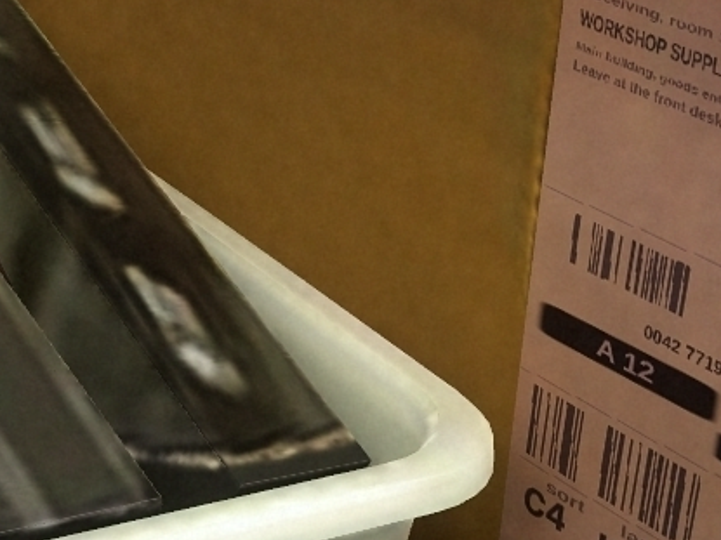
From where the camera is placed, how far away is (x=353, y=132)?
18.98 inches

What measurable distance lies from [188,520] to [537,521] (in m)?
0.128

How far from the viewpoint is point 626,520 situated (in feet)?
1.394

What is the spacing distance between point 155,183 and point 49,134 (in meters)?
0.026

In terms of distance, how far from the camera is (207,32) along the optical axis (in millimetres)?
527

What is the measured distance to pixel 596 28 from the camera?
0.409 meters

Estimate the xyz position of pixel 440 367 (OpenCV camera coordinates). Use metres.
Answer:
(0.018, 0.022, 0.469)

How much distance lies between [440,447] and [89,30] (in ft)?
0.800

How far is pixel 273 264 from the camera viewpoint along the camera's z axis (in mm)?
444

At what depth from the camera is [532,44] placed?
16.77 inches

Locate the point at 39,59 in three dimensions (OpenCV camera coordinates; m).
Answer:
(-0.077, -0.050, 0.492)

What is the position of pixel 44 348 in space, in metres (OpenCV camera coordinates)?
(-0.060, 0.015, 0.385)

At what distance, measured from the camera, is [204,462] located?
39.1 centimetres

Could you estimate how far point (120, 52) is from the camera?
1.852 feet

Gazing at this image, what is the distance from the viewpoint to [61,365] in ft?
1.253
